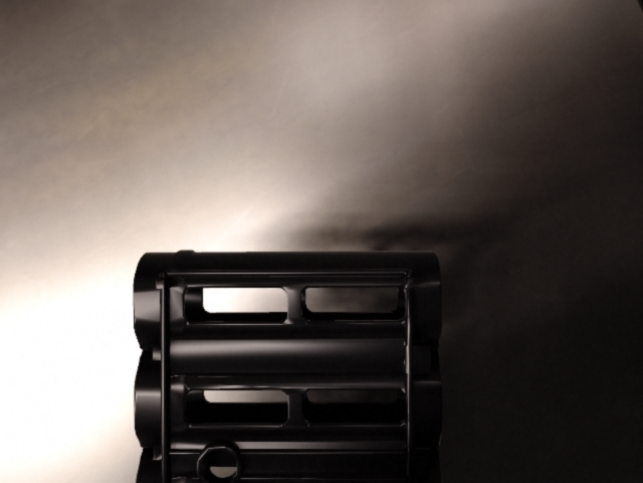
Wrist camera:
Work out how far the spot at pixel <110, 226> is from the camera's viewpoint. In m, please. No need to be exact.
0.20 m.

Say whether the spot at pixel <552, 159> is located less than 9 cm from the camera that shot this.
No.

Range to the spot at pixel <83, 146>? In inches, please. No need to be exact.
8 in.

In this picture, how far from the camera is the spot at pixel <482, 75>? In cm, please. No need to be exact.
20 cm.

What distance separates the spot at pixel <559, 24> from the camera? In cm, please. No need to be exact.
20 cm.

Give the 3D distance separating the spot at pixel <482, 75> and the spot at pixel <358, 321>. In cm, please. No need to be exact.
10 cm.

